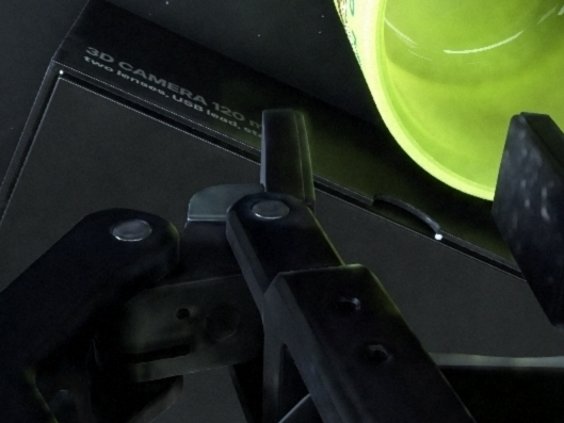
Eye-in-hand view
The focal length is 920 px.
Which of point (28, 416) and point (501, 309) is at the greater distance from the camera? Point (501, 309).
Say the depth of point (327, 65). 305 mm.
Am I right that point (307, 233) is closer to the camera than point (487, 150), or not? Yes.
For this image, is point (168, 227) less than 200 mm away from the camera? Yes.
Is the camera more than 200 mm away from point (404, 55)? Yes.
